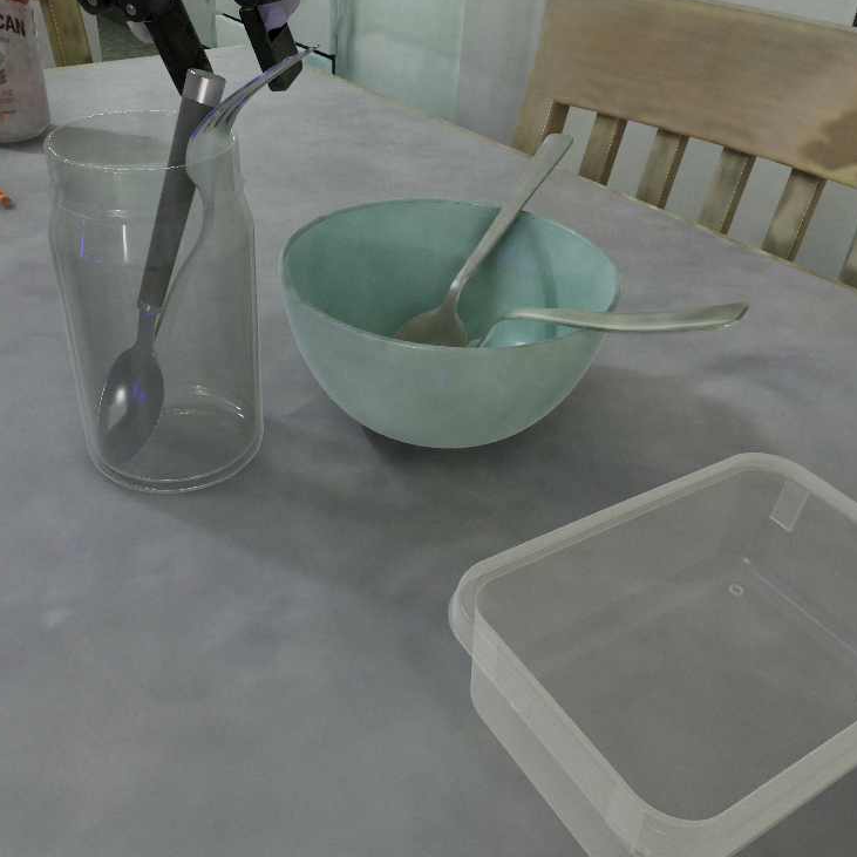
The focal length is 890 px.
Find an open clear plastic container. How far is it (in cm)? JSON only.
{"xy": [788, 653], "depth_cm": 31.4}
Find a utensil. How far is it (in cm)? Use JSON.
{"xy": [556, 145], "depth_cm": 45.3}
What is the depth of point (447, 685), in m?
0.297
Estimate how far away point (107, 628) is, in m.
0.309
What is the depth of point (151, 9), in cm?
38.2
